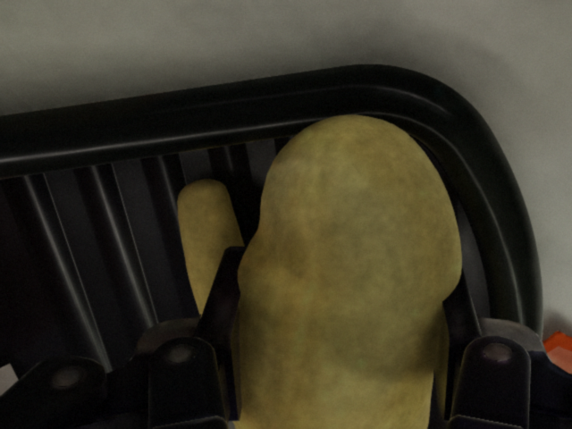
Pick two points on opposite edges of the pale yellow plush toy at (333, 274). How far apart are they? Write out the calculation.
Actual size ≈ 4.7 cm
Edge pixels: (238, 268), (458, 282)
Size in pixels = √((458 − 238)² + (282 − 268)²) = 220 px
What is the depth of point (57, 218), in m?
0.176
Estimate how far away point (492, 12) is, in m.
0.166
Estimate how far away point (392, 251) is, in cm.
12.6
